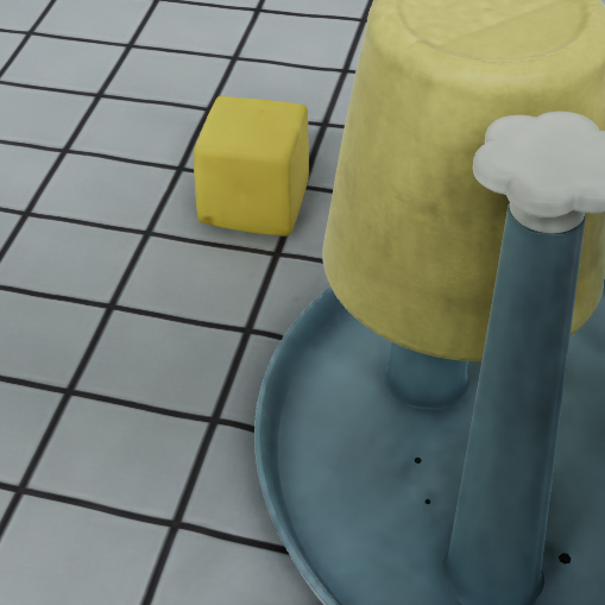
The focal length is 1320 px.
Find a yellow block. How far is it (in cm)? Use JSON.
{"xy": [252, 165], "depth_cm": 44.7}
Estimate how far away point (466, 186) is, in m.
0.307
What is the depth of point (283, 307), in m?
0.434
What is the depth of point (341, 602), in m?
0.341
